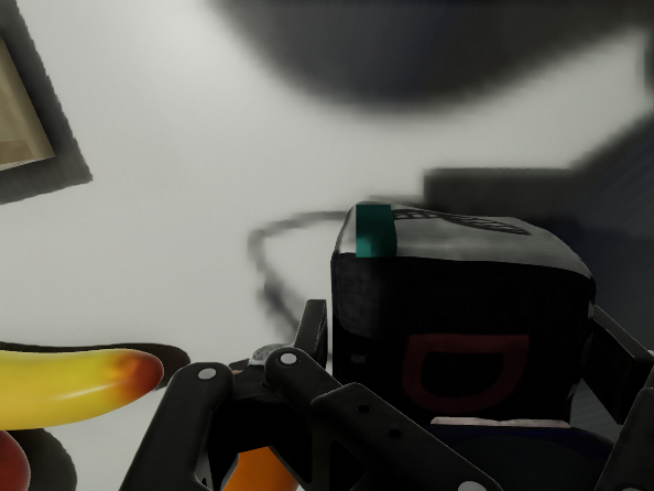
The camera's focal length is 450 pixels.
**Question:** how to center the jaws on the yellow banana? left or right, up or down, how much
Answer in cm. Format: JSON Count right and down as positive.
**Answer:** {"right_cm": -14.9, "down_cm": 4.6}

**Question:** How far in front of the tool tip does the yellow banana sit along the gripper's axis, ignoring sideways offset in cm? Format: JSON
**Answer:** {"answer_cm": 1.5}

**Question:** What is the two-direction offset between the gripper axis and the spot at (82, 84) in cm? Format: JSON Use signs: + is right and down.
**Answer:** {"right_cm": -15.0, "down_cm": -8.0}

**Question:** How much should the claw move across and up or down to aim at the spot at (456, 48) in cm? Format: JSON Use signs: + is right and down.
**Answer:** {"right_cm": 0.9, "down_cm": -9.3}

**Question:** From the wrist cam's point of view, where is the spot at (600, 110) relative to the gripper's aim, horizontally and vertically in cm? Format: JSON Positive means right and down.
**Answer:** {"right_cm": 7.3, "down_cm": -6.9}

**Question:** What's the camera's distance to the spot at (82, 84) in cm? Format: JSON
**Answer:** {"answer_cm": 19.5}

